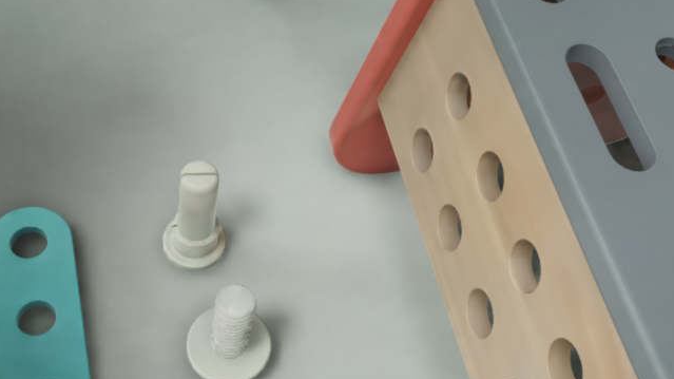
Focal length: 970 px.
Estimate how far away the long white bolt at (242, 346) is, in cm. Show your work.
Actual size ~ 3.4 cm
Endpoints: (202, 314), (265, 365)
Size in pixels = sqrt((265 - 202)**2 + (365 - 314)**2) = 81 px
Depth = focal length * actual size / size in pixels = 970 * 3.4 / 81 = 40.7 cm
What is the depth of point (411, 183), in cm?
38.5
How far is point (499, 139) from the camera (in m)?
0.329
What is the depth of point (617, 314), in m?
0.272
